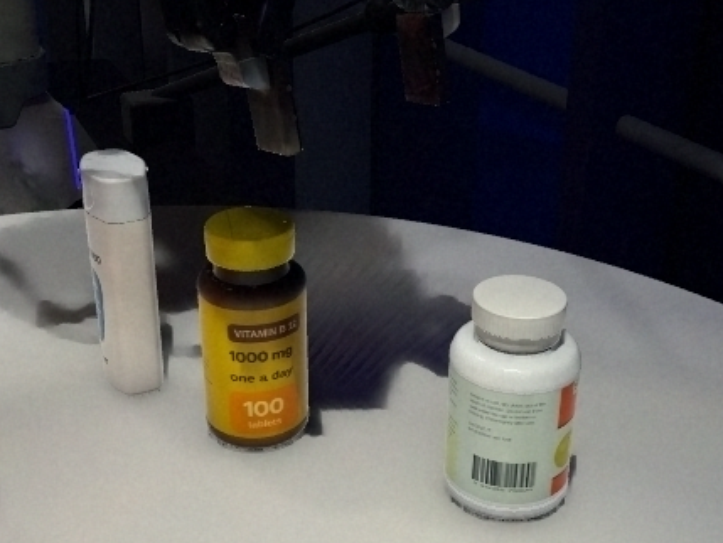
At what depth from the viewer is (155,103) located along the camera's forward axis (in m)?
1.292

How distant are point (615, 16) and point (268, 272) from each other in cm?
102.4

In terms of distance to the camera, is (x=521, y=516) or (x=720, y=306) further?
(x=720, y=306)

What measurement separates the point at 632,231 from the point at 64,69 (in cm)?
90.4

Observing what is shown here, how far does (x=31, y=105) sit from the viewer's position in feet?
3.024

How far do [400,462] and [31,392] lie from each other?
0.647 ft

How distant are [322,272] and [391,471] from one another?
21.3 cm

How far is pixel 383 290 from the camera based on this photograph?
2.128ft

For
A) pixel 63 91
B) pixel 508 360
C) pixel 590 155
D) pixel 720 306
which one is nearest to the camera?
pixel 508 360

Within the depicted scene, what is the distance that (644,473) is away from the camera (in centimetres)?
48.3

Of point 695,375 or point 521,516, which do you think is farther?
point 695,375

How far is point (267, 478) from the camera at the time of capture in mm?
479

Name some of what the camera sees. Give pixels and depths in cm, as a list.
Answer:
- brown bottle (272, 381): 48.1 cm
- white shampoo bottle (132, 338): 52.4 cm

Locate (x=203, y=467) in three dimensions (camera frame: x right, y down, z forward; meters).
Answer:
(-0.073, 0.091, 0.485)

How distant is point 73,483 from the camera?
0.475 meters

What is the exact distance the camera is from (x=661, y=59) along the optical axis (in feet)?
4.671

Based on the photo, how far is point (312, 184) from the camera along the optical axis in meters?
2.396

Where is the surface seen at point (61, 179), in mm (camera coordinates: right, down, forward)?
(-274, -84, 964)
